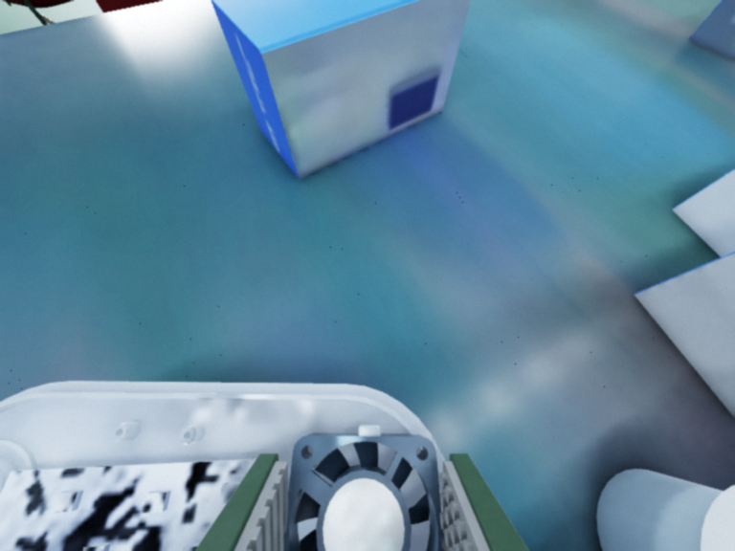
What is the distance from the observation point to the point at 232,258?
216 millimetres

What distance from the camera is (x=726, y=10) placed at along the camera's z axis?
327mm

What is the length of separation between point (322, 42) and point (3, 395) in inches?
11.95

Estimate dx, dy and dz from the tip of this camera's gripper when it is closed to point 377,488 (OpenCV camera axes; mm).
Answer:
(4, -3, 2)

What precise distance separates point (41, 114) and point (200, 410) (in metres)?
0.419

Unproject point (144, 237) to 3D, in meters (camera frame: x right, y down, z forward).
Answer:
(-0.183, -0.031, 0.224)

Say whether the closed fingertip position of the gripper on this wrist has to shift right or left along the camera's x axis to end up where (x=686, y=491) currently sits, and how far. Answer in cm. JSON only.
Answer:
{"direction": "right", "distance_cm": 14.7}

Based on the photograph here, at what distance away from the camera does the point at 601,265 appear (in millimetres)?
215

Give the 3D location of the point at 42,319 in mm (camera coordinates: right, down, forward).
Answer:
(-231, 32, 194)

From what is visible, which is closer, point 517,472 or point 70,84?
point 517,472

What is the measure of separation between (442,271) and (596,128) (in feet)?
0.807

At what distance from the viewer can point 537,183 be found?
251 mm

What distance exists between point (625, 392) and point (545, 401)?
0.173 ft

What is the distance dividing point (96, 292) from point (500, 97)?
1.392 feet

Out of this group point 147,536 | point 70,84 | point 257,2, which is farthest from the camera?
point 70,84

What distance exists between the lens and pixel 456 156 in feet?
0.873

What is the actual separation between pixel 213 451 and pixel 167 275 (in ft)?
0.574

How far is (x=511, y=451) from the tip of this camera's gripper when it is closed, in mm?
135

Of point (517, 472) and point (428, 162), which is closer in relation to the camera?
point (517, 472)

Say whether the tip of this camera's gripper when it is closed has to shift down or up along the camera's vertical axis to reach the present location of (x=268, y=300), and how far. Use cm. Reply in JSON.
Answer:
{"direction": "up", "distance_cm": 3.8}

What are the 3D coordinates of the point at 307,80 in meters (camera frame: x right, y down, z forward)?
(-0.041, -0.135, 0.189)

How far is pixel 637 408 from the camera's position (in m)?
0.171

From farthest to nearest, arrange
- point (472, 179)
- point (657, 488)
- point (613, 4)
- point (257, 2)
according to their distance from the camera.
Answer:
point (613, 4) → point (472, 179) → point (257, 2) → point (657, 488)

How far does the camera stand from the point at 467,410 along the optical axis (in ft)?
0.557

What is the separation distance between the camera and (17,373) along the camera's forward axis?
17.8 cm

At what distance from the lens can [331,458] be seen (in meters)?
0.078
